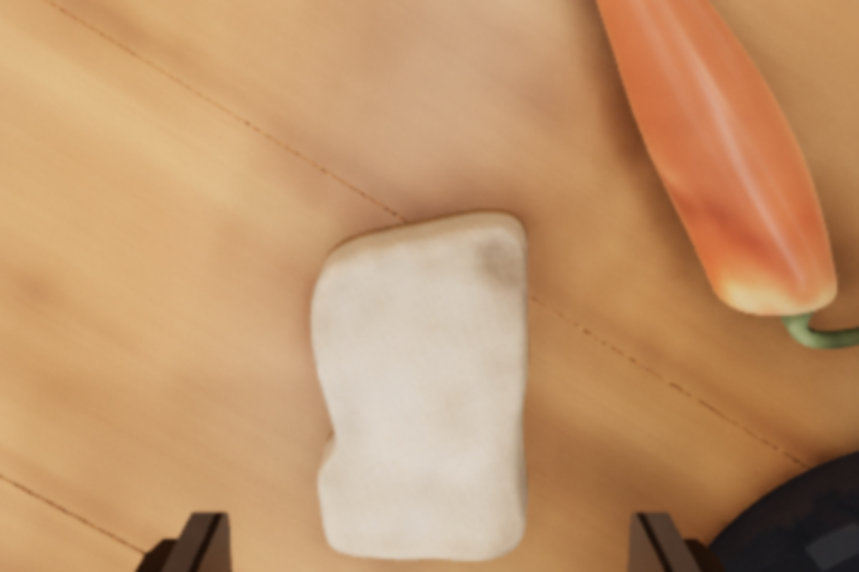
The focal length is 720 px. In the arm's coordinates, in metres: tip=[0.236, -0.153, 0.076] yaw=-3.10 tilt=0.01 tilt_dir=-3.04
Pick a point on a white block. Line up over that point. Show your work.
White block: at (437, 487)
Spot straight below the gripper: (425, 405)
Offset right in the image ≈ 0.003 m
Offset up in the image ≈ -0.027 m
Image right, in the arm's axes = (cos(yaw), sin(yaw)) = (cos(-3.10), sin(-3.10)) = (-0.999, -0.042)
Image up, in the arm's axes = (-sin(yaw), cos(yaw)) = (0.042, -0.999)
Move = offset right × image right + offset up × image up = 0.003 × (-0.999, -0.042) + (-0.027) × (0.042, -0.999) = (-0.004, 0.027) m
New position = tip + move = (0.236, -0.153) + (-0.004, 0.027) = (0.232, -0.126) m
Length of the move = √((-0.004)² + 0.027²) = 0.027 m
Already lined up (within 0.02 m)? 0.027 ≥ 0.02, so no
